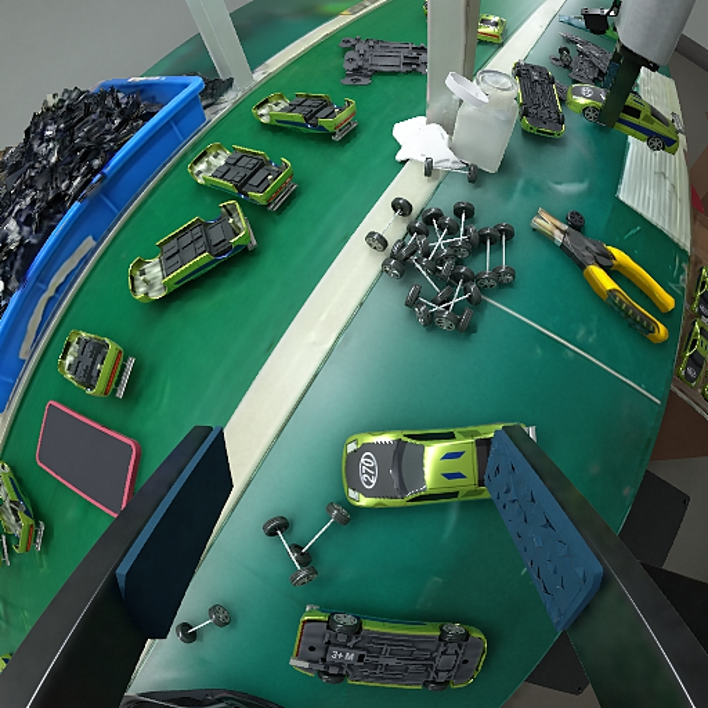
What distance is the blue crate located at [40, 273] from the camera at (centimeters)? The depth is 30.3 centimeters.
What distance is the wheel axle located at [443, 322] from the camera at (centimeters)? The depth is 27.0 centimeters.
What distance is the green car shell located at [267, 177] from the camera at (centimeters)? The depth is 33.8 centimeters.
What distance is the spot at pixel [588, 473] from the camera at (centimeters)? The depth is 23.7 centimeters.
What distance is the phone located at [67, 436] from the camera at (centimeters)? The depth is 29.9 centimeters.
